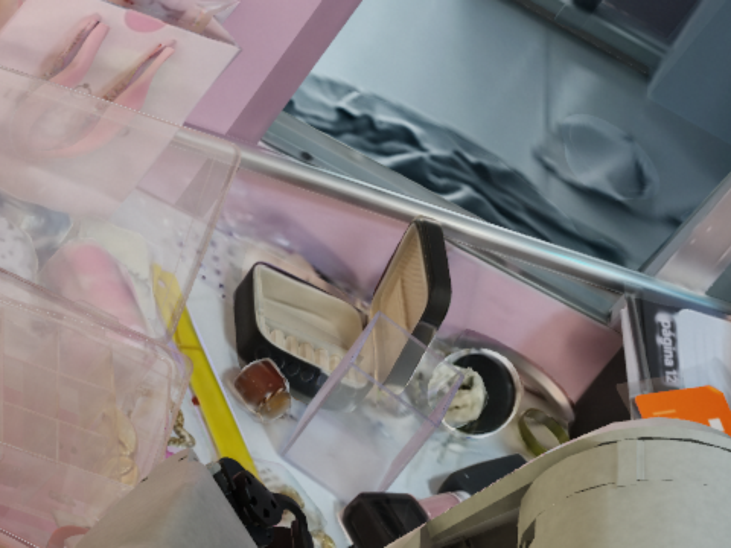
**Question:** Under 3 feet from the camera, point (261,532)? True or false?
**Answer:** False.

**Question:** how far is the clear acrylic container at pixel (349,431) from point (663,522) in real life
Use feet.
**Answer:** 3

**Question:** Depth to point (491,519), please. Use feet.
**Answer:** 5

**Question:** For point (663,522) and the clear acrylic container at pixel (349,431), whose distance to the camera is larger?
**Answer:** clear acrylic container at pixel (349,431)

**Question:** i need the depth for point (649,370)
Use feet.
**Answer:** 8

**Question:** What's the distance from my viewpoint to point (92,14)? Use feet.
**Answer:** 8

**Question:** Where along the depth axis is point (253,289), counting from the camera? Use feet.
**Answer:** 8

